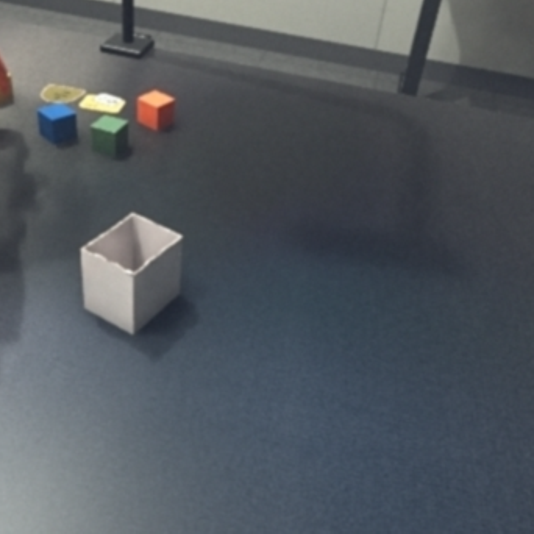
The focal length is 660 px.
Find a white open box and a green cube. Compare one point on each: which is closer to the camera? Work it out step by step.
White open box: at (119, 291), depth ≈ 47.5 cm
Green cube: at (111, 139), depth ≈ 68.0 cm
Depths: 47.5 < 68.0
Closer: white open box
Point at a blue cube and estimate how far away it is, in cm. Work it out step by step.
Pixel: (50, 128)
Opposite edges: (55, 104), (60, 143)
Size in pixels = √((60 − 55)² + (143 − 104)²) = 39 px
Actual size ≈ 4.3 cm
Distance from the camera = focal length × actual size ÷ size in pixels = 660 × 4.3 ÷ 39 = 72.8 cm
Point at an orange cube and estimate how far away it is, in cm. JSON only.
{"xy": [158, 108], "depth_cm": 73.3}
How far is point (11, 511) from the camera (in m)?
0.373
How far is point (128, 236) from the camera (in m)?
0.522
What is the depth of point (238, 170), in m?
0.695
